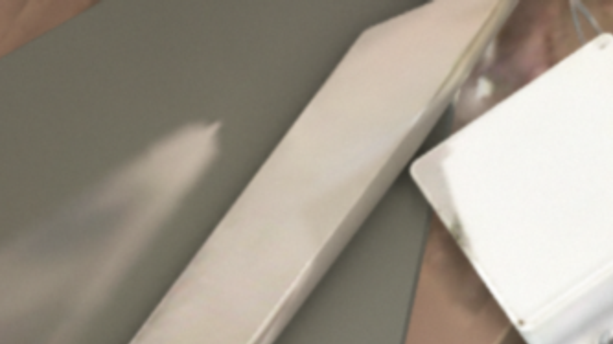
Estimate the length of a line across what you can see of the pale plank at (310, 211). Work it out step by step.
Physical size ≈ 5.3 cm
Opposite edges: (257, 172), (349, 240)
Size in pixels = √((349 − 257)² + (240 − 172)²) = 114 px
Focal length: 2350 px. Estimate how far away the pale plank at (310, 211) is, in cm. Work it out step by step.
Distance from the camera = focal length × physical size ÷ size in pixels = 2350 × 5.3 ÷ 114 = 109.3 cm
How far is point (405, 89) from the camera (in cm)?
109.1
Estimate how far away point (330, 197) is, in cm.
108.7
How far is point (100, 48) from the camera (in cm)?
115.1
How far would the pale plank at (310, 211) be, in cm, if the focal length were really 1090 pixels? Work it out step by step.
Distance from the camera = focal length × physical size ÷ size in pixels = 1090 × 5.3 ÷ 114 = 50.7 cm
